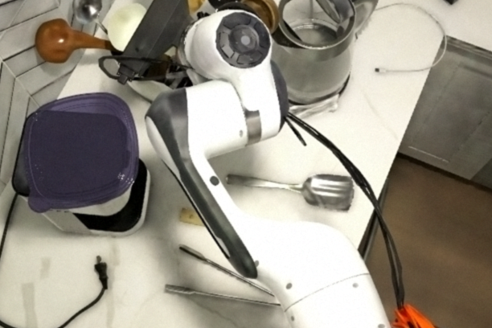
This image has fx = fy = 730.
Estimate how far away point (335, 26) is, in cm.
137.1
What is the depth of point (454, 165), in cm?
209.3
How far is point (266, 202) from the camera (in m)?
1.336
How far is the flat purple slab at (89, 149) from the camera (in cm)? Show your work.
Real size ≈ 17.4 cm
Opposite edges: (23, 158), (138, 143)
Apparent size = sqrt((138 - 23)^2 + (158 - 143)^2) = 116 px
Distance = focal length * real size / apparent size = 730 * 17.4 / 116 = 109.5 cm
